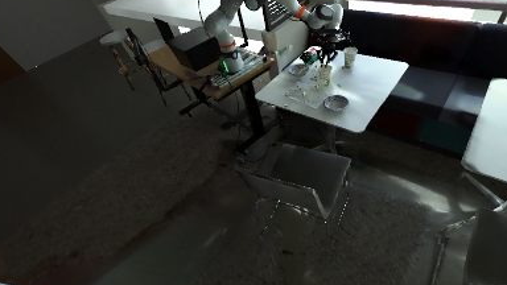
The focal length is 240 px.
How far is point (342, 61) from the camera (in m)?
1.739
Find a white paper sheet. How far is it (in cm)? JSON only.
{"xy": [317, 100], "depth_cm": 148.9}
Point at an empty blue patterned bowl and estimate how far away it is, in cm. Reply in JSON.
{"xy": [343, 103], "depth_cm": 143.0}
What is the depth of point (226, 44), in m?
1.653
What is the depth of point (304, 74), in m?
1.670
